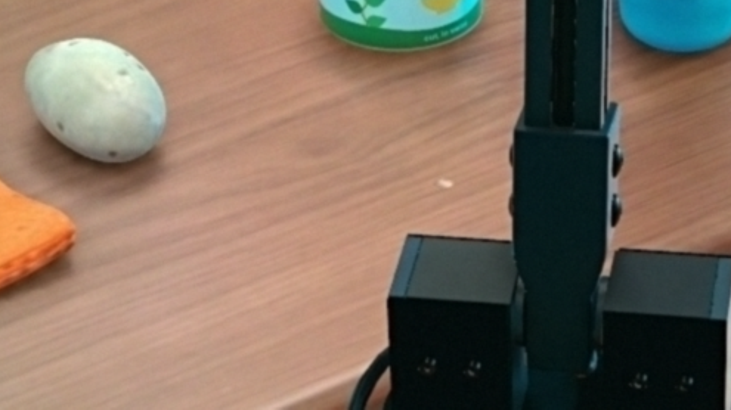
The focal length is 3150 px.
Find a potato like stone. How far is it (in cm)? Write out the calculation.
Pixel: (114, 127)
Endpoints: (56, 137), (135, 59)
Apparent span = sqrt((135 - 56)^2 + (137 - 59)^2) = 111 px
True span ≈ 4.0 cm
Depth = focal length * true span / apparent span = 3150 * 4.0 / 111 = 113.5 cm
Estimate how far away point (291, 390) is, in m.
1.009
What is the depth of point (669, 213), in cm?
109.0
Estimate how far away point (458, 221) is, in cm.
108.8
